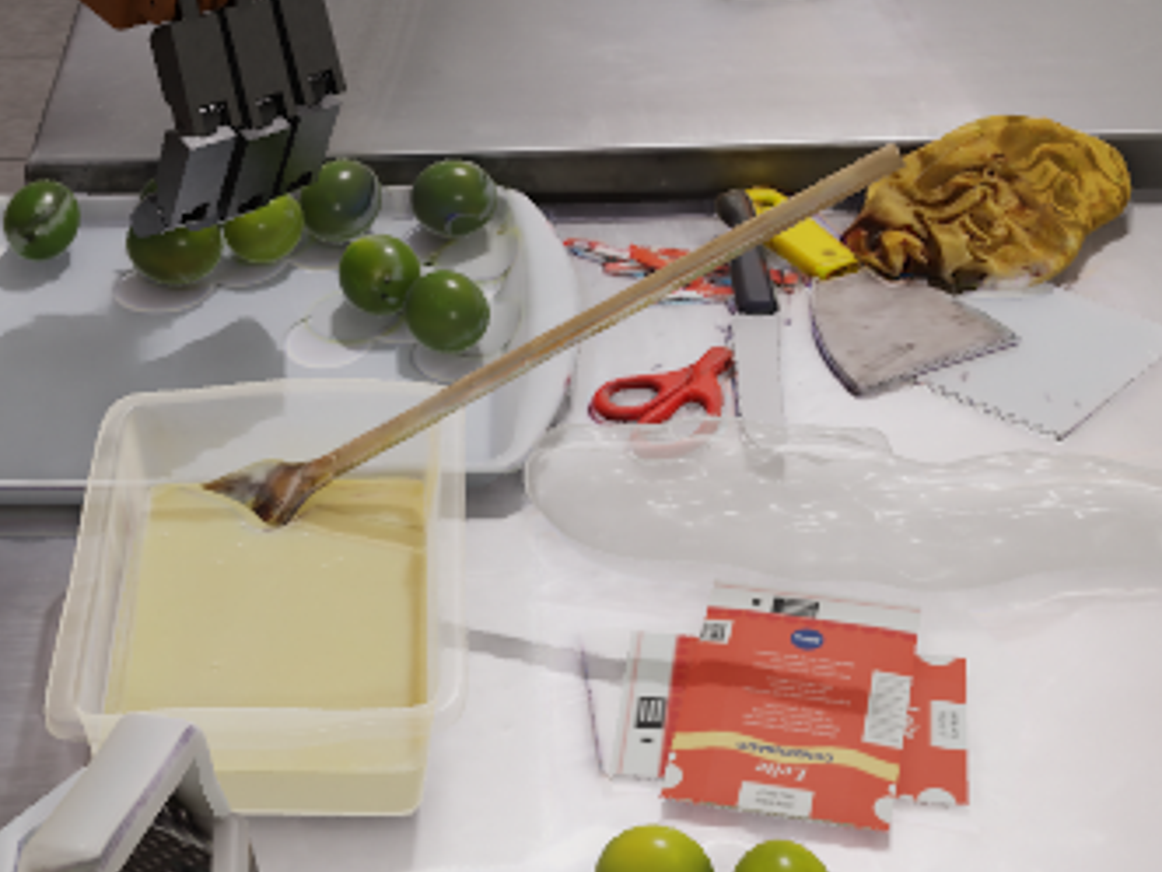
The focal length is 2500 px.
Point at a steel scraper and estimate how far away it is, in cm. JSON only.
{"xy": [862, 316], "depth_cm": 146.8}
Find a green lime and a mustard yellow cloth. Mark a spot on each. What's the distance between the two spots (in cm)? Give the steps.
Green lime: at (428, 313), depth ≈ 143.9 cm
Mustard yellow cloth: at (988, 236), depth ≈ 150.3 cm
Gap across the image ≈ 34.1 cm
Depth gap = 150.3 − 143.9 = 6.4 cm
Total distance = √(gap across the image² + depth gap²) = √(34.1² + 6.4²) = 34.7 cm
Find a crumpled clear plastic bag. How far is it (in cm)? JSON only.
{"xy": [1030, 509], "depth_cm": 125.7}
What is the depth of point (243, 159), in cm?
140.7
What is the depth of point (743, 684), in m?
1.197
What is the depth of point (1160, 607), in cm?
124.0
